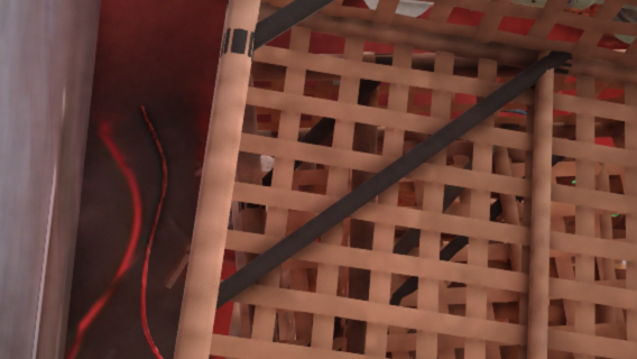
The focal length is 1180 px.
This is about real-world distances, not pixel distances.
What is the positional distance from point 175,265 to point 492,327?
3.902 feet

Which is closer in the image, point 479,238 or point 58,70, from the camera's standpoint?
point 479,238

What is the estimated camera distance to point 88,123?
6.388 ft

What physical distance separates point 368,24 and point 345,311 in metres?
0.202

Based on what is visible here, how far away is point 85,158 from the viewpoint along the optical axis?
6.334 ft

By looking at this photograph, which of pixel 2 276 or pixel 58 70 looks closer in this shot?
pixel 2 276

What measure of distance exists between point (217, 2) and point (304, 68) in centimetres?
132.0

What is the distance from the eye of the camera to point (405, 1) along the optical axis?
4.005 feet

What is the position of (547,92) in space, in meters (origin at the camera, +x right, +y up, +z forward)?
(0.154, 0.058, 0.797)

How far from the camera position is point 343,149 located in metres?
0.772

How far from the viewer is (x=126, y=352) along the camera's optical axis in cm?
181.2

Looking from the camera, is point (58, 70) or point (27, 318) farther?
point (58, 70)

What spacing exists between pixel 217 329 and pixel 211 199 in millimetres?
1259

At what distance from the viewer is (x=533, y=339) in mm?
728

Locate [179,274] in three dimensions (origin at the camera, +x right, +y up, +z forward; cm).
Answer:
(-21.9, -15.0, 187.3)

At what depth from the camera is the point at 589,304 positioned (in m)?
0.754

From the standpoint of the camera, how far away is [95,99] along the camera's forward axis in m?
1.975
